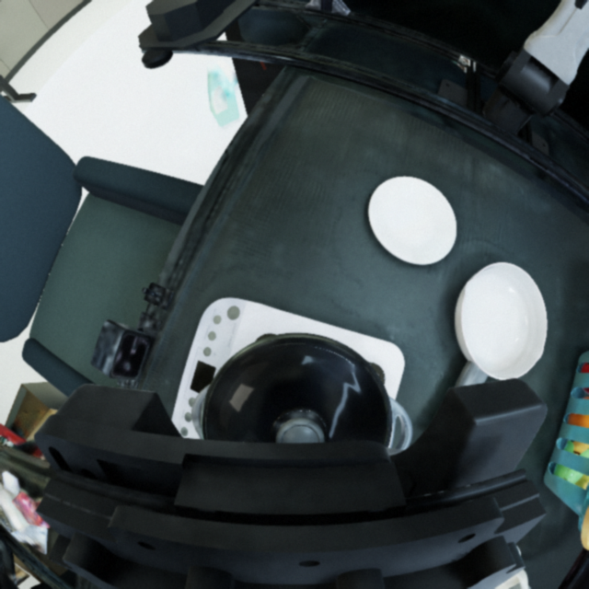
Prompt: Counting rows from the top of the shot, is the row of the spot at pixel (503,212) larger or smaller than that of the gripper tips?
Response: smaller

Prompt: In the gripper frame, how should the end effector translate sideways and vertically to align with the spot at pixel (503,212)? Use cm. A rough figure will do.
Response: right by 25, up by 11

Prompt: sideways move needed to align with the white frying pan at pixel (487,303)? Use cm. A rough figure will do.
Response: right by 20

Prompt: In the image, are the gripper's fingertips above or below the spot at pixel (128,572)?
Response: above

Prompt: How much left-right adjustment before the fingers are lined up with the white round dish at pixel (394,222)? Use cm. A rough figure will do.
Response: right by 10

